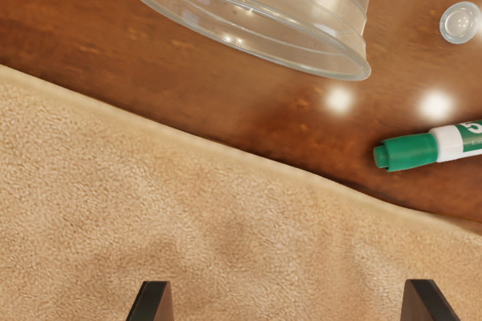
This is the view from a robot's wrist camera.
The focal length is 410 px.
Input: How far must you still advance to be level with the spot at pixel [132, 197], in inches? Round it.
Output: About 3 inches, forward only.
Input: Which vertical way does the arm shift, in its camera's picture, to aim straight at the spot at pixel [369, 157]?
Output: Shift up, then it points at the spot at pixel [369, 157].
Input: Estimate how far from the lens the spot at pixel [369, 157] is. Report lengths in inches. Round it.
Output: It's about 8 inches away.
Input: Left or right: where is the spot at pixel [369, 157] relative to the jaws?
Output: From what I can see, right.
Input: Does the direction the gripper faces take it within 2 inches of the spot at pixel [132, 197]?
Output: No.
